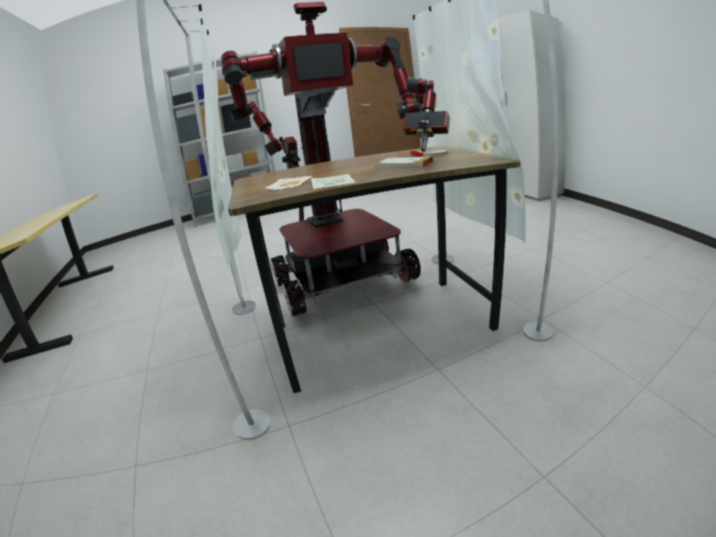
### Measure the spot at <362, 412> to the spot at <533, 285>, straight line.
Options: 119.5 centimeters | 72.2 centimeters | 43.6 centimeters
119.5 centimeters

### Out of the spot at <601, 385> and the spot at <533, 285>, which is closer in?
Options: the spot at <533, 285> | the spot at <601, 385>
the spot at <601, 385>

### Tell me the distance between the camera and the spot at <281, 191>.
Options: 150.5 centimeters | 75.5 centimeters | 106.6 centimeters
106.6 centimeters

### Say the depth of the spot at <252, 321>.
Options: 181.3 centimeters | 97.1 centimeters | 52.0 centimeters
181.3 centimeters

### Is the separation between the spot at <22, 406> and the camera under 70 centimeters?
Options: No | Yes
No

### Find the real distance, not the image one, between the spot at <252, 321> and the spot at <601, 385>.
Options: 164.9 centimeters | 110.0 centimeters
164.9 centimeters

### How far do you reckon the spot at <164, 399> is from the spot at <22, 406>?
Options: 56.9 centimeters | 96.1 centimeters
96.1 centimeters

### Distance of the spot at <362, 412> from the lens?
Options: 83.0 centimeters | 58.4 centimeters | 167.8 centimeters | 118.0 centimeters
118.0 centimeters

